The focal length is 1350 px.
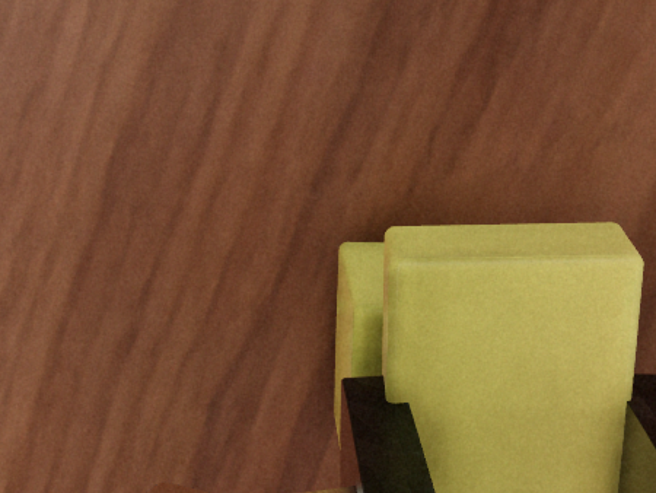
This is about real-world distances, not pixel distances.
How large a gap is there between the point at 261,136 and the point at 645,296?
2.50 inches

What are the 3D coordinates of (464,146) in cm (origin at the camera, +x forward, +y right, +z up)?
(20.1, 2.0, 1.4)

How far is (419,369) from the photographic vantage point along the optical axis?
6.19 inches

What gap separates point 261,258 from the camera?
0.20 metres

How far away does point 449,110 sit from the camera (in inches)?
7.86

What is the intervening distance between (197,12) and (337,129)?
0.086 feet

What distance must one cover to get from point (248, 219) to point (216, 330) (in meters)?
0.02

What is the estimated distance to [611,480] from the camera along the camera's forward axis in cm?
16.3

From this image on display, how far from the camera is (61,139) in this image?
7.79 inches

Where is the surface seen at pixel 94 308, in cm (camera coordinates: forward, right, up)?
(20.6, -3.6, -0.9)

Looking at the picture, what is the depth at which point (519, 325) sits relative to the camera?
0.16 m

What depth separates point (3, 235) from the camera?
20.2 centimetres

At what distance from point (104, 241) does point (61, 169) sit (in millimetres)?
12

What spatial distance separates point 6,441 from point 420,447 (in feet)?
0.29

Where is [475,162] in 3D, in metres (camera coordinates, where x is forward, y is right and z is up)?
(0.202, 0.022, 0.012)

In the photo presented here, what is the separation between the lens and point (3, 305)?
20.5 centimetres

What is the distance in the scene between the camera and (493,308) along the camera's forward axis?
0.16m
